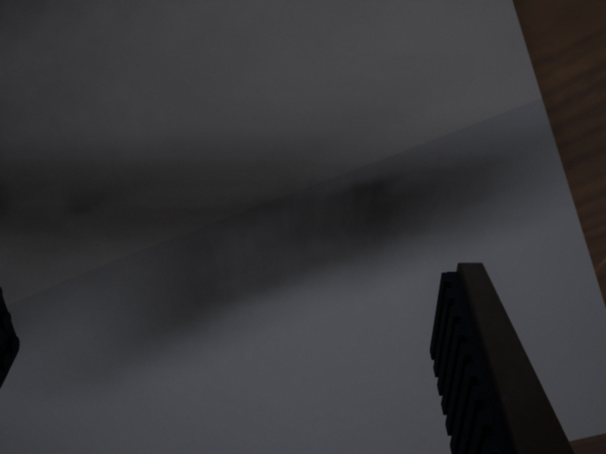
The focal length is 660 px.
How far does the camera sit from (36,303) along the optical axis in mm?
177

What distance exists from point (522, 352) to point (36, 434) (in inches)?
7.51

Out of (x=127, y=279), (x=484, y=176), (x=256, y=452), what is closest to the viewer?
(x=484, y=176)

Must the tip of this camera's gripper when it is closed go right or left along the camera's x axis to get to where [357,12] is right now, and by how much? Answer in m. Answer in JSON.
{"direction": "right", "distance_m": 0.024}

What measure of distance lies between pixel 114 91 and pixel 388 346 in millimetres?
115

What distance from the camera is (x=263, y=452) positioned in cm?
24.3

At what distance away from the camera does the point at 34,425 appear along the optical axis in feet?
0.741

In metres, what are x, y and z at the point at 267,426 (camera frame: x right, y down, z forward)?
(-0.012, 0.069, 0.231)

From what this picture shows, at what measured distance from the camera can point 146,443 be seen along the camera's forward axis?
235 millimetres

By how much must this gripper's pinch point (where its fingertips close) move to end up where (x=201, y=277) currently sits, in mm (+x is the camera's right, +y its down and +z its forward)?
(-12, 5, 42)

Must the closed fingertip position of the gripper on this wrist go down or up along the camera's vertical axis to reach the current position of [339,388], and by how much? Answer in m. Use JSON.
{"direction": "down", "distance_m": 0.046}

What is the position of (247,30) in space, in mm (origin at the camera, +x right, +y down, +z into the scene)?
(-10, -35, 118)

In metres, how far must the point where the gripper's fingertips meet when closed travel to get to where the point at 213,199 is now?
0.026

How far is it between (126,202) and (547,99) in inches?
3.66

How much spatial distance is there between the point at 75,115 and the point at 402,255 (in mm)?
84

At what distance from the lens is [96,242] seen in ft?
0.528

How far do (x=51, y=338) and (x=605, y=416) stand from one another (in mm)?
193

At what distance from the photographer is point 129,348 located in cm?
19.4

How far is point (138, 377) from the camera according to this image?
0.204m

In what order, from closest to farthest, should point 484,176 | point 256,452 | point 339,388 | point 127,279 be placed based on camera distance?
point 484,176
point 127,279
point 339,388
point 256,452

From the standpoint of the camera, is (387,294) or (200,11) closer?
(200,11)

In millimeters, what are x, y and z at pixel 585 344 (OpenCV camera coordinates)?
(86, 36, 203)

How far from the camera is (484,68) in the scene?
126mm

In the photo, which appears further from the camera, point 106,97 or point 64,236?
point 64,236

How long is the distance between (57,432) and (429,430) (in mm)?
132

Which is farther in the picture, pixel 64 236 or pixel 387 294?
pixel 387 294

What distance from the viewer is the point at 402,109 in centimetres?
13.2
